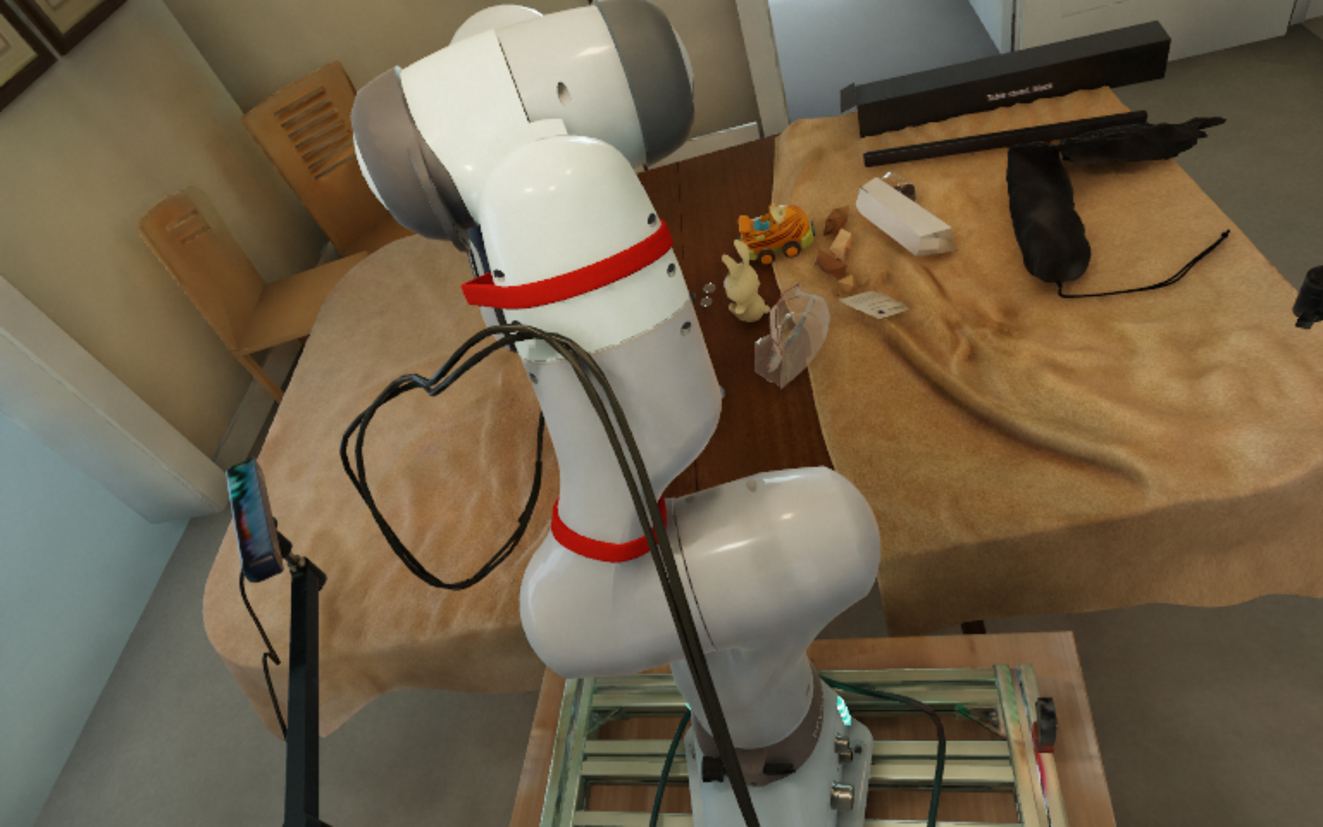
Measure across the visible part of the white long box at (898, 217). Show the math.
Real span ≈ 17.1 cm
Endpoints: (859, 190), (948, 251)
Span in pixels = sqrt((948 - 859)^2 + (251 - 190)^2) = 108 px
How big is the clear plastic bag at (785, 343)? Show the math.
Real span ≈ 13.8 cm
Endpoints: (763, 377), (817, 296)
Span in pixels = sqrt((817 - 763)^2 + (377 - 296)^2) = 97 px
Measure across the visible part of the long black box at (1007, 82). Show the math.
Real span ≈ 9.6 cm
Endpoints: (1001, 53), (1012, 106)
Span in pixels = sqrt((1012 - 1001)^2 + (106 - 53)^2) = 54 px
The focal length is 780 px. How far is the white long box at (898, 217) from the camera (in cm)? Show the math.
Depth = focal length * real span / span in pixels = 780 * 17.1 / 108 = 123.5 cm
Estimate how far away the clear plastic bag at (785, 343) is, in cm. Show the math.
Depth = focal length * real span / span in pixels = 780 * 13.8 / 97 = 111.0 cm
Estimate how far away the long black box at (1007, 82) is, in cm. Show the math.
Depth = focal length * real span / span in pixels = 780 * 9.6 / 54 = 138.7 cm
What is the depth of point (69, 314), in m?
2.10
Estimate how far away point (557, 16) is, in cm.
47.1
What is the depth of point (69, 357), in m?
2.06
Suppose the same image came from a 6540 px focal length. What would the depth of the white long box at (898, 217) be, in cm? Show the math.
Depth = focal length * real span / span in pixels = 6540 * 17.1 / 108 = 1035.5 cm
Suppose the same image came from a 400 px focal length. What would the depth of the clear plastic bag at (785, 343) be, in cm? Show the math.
Depth = focal length * real span / span in pixels = 400 * 13.8 / 97 = 56.9 cm
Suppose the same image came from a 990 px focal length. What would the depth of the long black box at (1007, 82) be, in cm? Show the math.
Depth = focal length * real span / span in pixels = 990 * 9.6 / 54 = 176.0 cm
